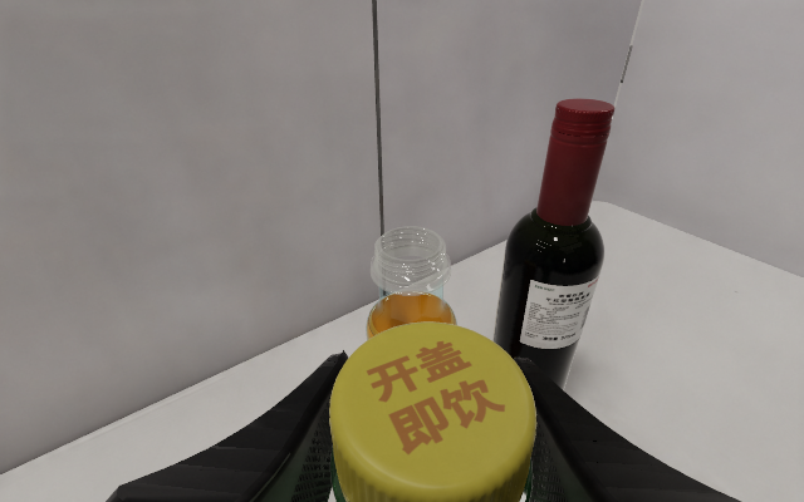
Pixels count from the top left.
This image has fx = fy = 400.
Q1. How far ahead, along the approach direction, is the wine bottle located at 563,285 from the gripper fingers?
A1. 125 mm.

Q2. lateral offset of the wine bottle located at 563,285 from the gripper fingers?
A2. Right 82 mm.

